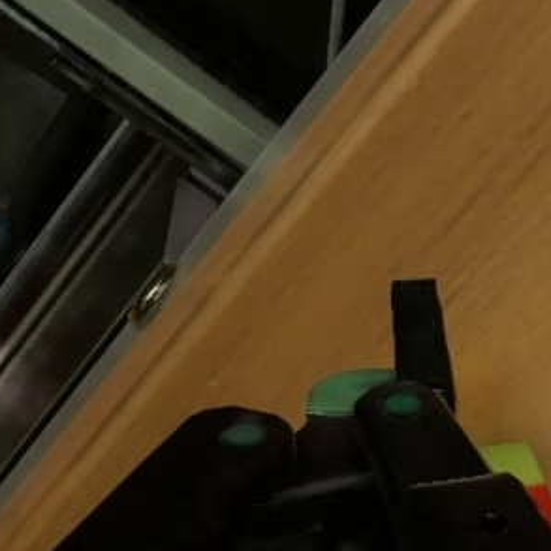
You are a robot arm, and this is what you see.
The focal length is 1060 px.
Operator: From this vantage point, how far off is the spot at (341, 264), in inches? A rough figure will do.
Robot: 10
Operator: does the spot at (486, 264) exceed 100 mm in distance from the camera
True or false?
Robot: true
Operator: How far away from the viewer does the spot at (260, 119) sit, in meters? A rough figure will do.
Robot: 0.36
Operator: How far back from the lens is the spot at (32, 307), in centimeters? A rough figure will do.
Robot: 56
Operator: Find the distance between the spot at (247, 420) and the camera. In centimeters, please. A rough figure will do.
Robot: 12
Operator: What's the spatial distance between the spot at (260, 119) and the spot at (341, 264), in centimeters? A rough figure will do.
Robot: 12
